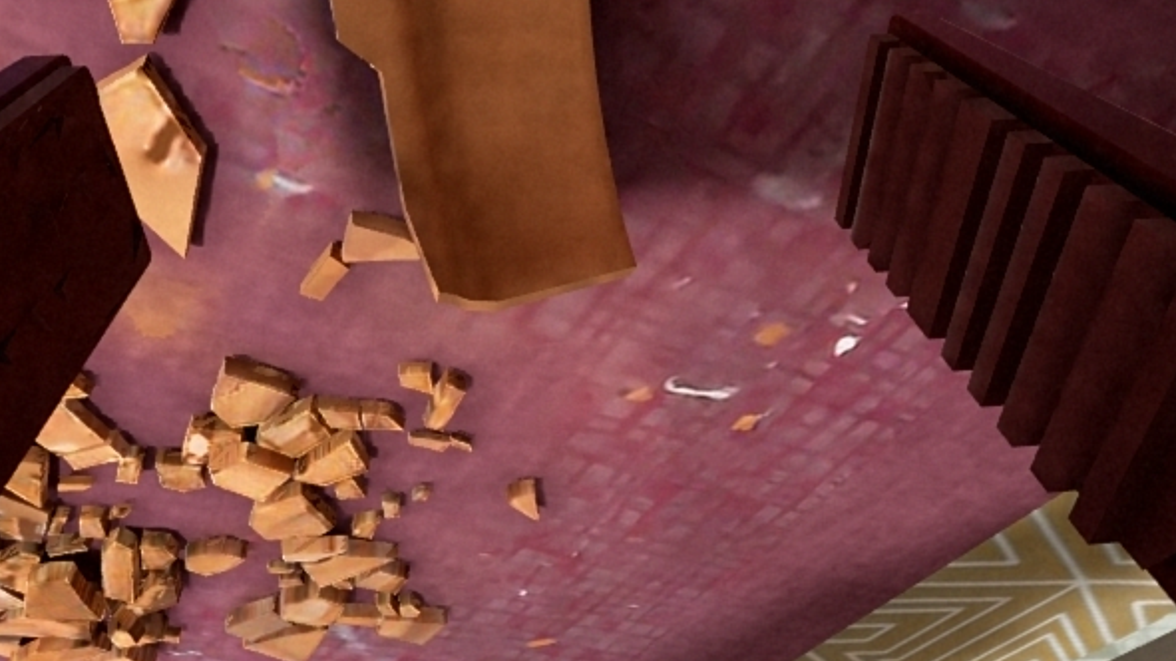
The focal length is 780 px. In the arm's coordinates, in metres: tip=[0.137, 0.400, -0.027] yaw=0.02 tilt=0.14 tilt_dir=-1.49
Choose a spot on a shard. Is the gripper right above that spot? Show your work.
Shard: at (245, 401)
Going straight down, the gripper lands at: (488, 14)
Offset right in the image ≈ -0.053 m
Offset up in the image ≈ -0.081 m
Image right, in the arm's axes = (cos(yaw), sin(yaw)) = (cos(0.02), sin(0.02)) = (1.000, 0.020)
Image up, in the arm's axes = (-sin(yaw), cos(yaw)) = (-0.020, 1.000)
Move = offset right × image right + offset up × image up = -0.053 × (1.000, 0.020) + (-0.081) × (-0.020, 1.000) = (-0.051, -0.082) m
New position = tip + move = (0.137, 0.400) + (-0.051, -0.082) = (0.086, 0.318) m
Distance to move = √((-0.051)² + (-0.082)²) = 0.097 m
Lined up (within 0.02 m)? 0.097 ≥ 0.02, so no
